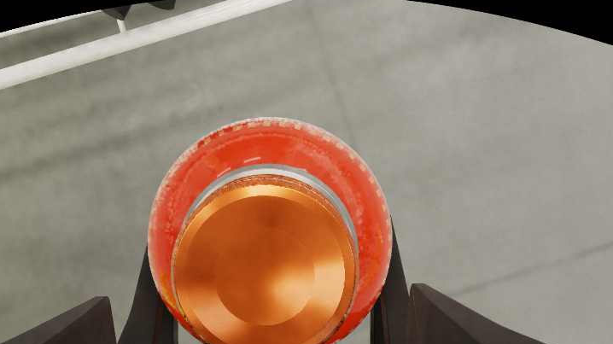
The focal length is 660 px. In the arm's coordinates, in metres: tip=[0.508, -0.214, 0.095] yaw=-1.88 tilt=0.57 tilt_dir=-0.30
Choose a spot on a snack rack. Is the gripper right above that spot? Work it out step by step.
Snack rack: at (74, 53)
Going straight down, the gripper lands at: (262, 311)
Offset right in the image ≈ -0.139 m
Offset up in the image ≈ 0.159 m
Image right, in the arm's axes = (cos(yaw), sin(yaw)) = (cos(-1.88), sin(-1.88)) = (-0.304, -0.953)
Image up, in the arm's axes = (-sin(yaw), cos(yaw)) = (0.953, -0.304)
Move = offset right · image right + offset up · image up = -0.139 · (-0.304, -0.953) + 0.159 · (0.953, -0.304) = (0.194, 0.084) m
Target = tip + move = (0.508, -0.214) + (0.194, 0.084) = (0.702, -0.130) m
Length of the move = √(0.194² + 0.084²) = 0.211 m
Lined up (within 0.02 m)? 0.211 ≥ 0.02, so no
